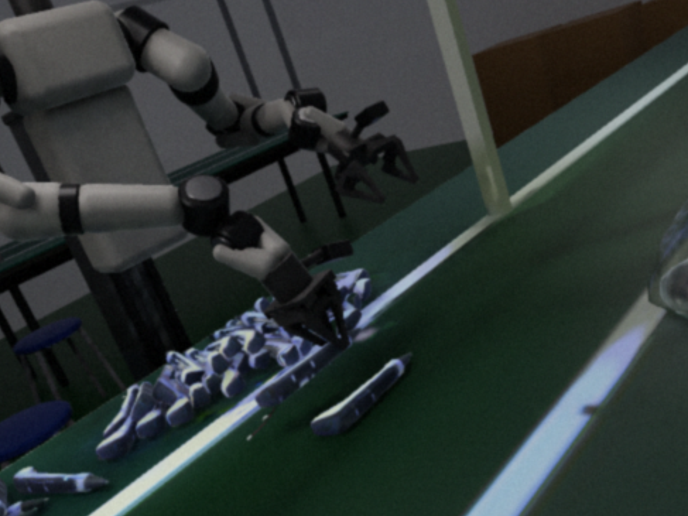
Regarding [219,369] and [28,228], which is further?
[219,369]

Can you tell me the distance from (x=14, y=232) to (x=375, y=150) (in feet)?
1.899

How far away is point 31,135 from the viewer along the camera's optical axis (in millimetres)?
1135

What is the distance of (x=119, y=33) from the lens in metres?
1.149

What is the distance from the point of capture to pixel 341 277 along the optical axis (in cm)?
131.6

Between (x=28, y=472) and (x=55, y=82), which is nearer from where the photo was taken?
(x=28, y=472)

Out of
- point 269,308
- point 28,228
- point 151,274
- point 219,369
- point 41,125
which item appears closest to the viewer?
point 28,228

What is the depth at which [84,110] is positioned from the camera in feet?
3.710

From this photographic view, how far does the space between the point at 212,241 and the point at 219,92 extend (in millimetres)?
524

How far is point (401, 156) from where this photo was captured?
1203 millimetres

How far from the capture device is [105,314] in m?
1.357

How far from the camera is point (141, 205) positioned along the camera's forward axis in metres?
0.869

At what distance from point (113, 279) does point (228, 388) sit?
15.83 inches

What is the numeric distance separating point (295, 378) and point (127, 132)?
1.847 ft

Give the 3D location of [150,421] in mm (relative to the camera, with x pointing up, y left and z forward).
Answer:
(-229, 271, 968)

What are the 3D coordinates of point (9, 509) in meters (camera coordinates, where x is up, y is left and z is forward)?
(-0.318, 0.424, 0.874)

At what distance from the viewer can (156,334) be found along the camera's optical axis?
4.404 feet
